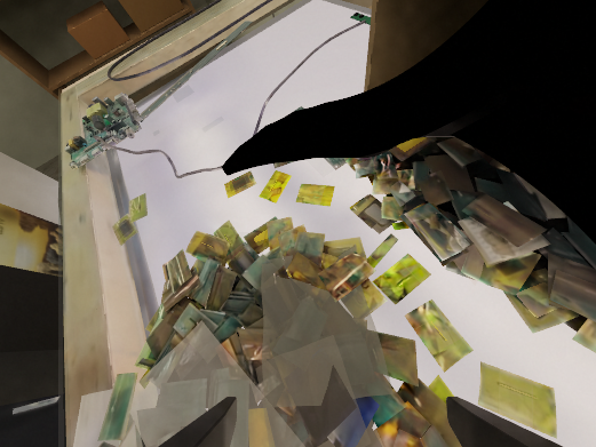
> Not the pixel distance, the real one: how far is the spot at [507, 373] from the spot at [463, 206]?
about 4.8 inches
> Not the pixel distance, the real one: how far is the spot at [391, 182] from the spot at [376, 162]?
about 1.0 inches
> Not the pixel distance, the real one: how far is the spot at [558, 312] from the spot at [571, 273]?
about 1.1 inches
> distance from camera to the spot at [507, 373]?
about 5.9 inches
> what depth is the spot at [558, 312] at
about 5.7 inches
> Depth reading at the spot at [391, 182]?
about 8.6 inches
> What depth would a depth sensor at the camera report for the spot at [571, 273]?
about 5.6 inches
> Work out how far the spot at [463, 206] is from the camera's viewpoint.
about 6.9 inches
